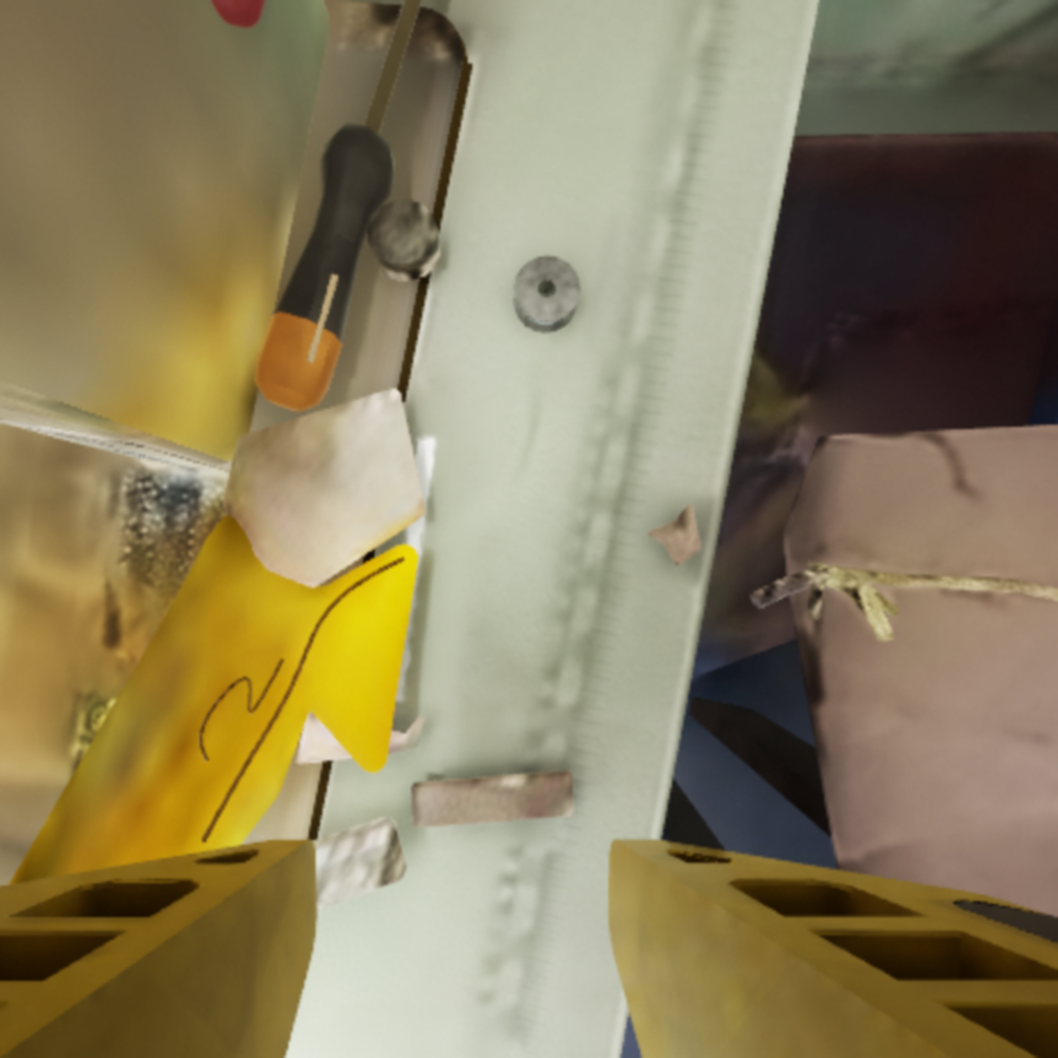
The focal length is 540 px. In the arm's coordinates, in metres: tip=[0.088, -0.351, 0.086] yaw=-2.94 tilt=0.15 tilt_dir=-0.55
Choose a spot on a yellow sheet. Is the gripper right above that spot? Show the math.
Yellow sheet: pixel (173, 784)
Spot straight below the gripper: (495, 690)
Error right in the image ≈ -0.094 m
Error up in the image ≈ -0.023 m
Image right, in the arm's axes = (cos(yaw), sin(yaw)) = (cos(-2.94), sin(-2.94)) = (-0.980, -0.200)
Image up, in the arm's axes = (-sin(yaw), cos(yaw)) = (0.200, -0.980)
Move = error right · image right + error up · image up = -0.094 · (-0.980, -0.200) + (-0.023) · (0.200, -0.980) = (0.088, 0.041) m
New position = tip + move = (0.088, -0.351) + (0.088, 0.041) = (0.176, -0.310) m
Distance to move = √(0.088² + 0.041²) = 0.097 m
Lined up (within 0.02 m)? 0.097 ≥ 0.02, so no
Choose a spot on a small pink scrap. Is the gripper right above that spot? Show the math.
Small pink scrap: pixel (684, 534)
Spot straight below the gripper: (495, 690)
Error right in the image ≈ 0.061 m
Error up in the image ≈ 0.052 m
Image right, in the arm's axes = (cos(yaw), sin(yaw)) = (cos(-2.94), sin(-2.94)) = (-0.980, -0.200)
Image up, in the arm's axes = (-sin(yaw), cos(yaw)) = (0.200, -0.980)
Move = error right · image right + error up · image up = 0.061 · (-0.980, -0.200) + 0.052 · (0.200, -0.980) = (-0.049, -0.063) m
New position = tip + move = (0.088, -0.351) + (-0.049, -0.063) = (0.039, -0.414) m
Distance to move = √((-0.049)² + (-0.063)²) = 0.080 m
Lined up (within 0.02 m)? 0.080 ≥ 0.02, so no
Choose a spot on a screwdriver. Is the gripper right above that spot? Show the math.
Screwdriver: pixel (282, 359)
Spot straight below the gripper: (495, 690)
Error right in the image ≈ -0.065 m
Error up in the image ≈ 0.106 m
Image right, in the arm's axes = (cos(yaw), sin(yaw)) = (cos(-2.94), sin(-2.94)) = (-0.980, -0.200)
Image up, in the arm's axes = (-sin(yaw), cos(yaw)) = (0.200, -0.980)
Move = error right · image right + error up · image up = -0.065 · (-0.980, -0.200) + 0.106 · (0.200, -0.980) = (0.085, -0.091) m
New position = tip + move = (0.088, -0.351) + (0.085, -0.091) = (0.173, -0.442) m
Distance to move = √(0.085² + (-0.091)²) = 0.125 m
Lined up (within 0.02 m)? 0.125 ≥ 0.02, so no
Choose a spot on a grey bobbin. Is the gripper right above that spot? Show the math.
Grey bobbin: pixel (548, 312)
Spot straight below the gripper: (495, 690)
Error right in the image ≈ 0.018 m
Error up in the image ≈ 0.125 m
Image right, in the arm's axes = (cos(yaw), sin(yaw)) = (cos(-2.94), sin(-2.94)) = (-0.980, -0.200)
Image up, in the arm's axes = (-sin(yaw), cos(yaw)) = (0.200, -0.980)
Move = error right · image right + error up · image up = 0.018 · (-0.980, -0.200) + 0.125 · (0.200, -0.980) = (0.007, -0.126) m
New position = tip + move = (0.088, -0.351) + (0.007, -0.126) = (0.095, -0.477) m
Distance to move = √(0.007² + (-0.126)²) = 0.126 m
Lined up (within 0.02 m)? 0.126 ≥ 0.02, so no
